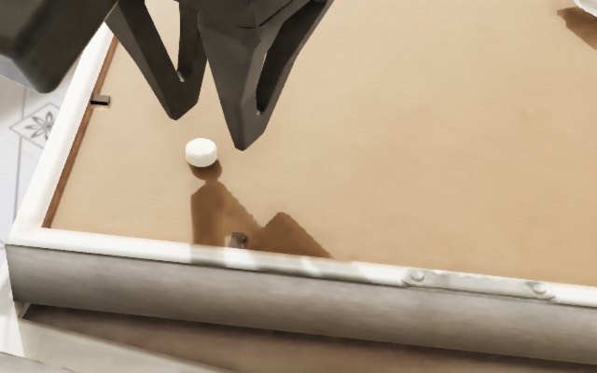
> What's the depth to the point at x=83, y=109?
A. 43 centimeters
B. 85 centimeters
A. 43 centimeters
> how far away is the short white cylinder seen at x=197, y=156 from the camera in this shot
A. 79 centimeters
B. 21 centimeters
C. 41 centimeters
C. 41 centimeters
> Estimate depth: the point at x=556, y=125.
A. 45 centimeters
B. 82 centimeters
A. 45 centimeters
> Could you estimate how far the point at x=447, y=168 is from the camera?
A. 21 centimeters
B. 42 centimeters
B. 42 centimeters
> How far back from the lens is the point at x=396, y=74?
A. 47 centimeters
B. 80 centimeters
A. 47 centimeters
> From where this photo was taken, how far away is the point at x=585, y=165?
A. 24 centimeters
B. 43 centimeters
B. 43 centimeters
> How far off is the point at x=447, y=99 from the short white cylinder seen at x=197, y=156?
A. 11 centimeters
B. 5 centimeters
A. 11 centimeters
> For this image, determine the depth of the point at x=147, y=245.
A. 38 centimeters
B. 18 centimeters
A. 38 centimeters
